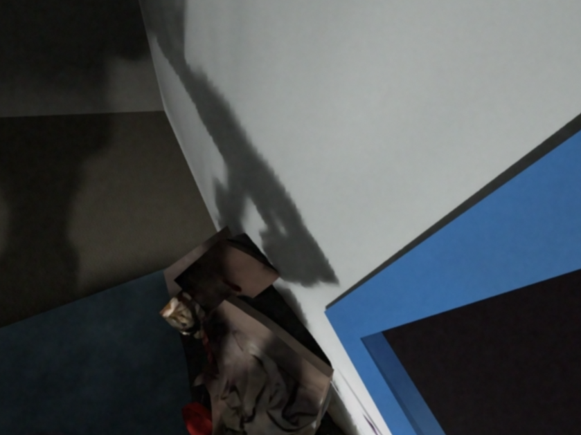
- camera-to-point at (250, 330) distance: 51 centimetres.
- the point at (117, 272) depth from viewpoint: 116 centimetres.
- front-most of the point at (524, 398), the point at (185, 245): The point at (524, 398).
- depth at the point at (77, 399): 86 centimetres.
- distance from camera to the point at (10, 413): 81 centimetres.
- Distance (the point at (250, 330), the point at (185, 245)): 94 centimetres.
